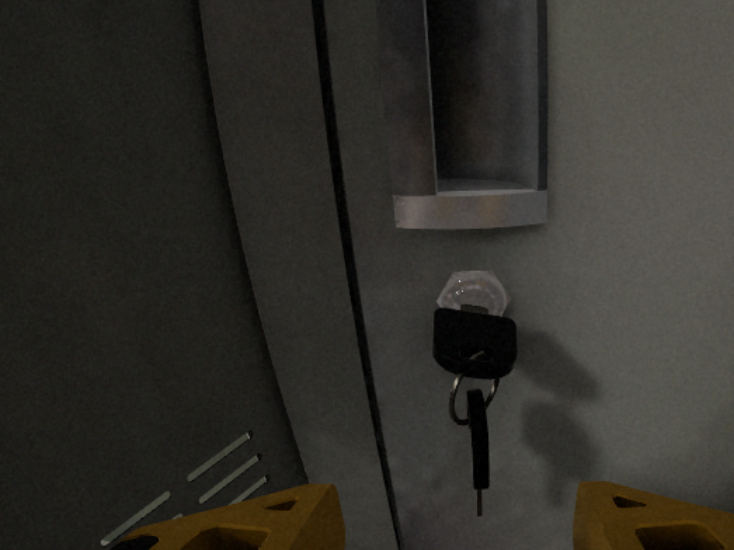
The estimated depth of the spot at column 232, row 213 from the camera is 159 millimetres.
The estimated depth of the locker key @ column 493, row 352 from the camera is 132 millimetres.
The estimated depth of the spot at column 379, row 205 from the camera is 149 millimetres.
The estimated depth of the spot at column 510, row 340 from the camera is 137 millimetres.
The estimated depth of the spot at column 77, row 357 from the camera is 132 millimetres.
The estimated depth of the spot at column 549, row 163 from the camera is 135 millimetres.
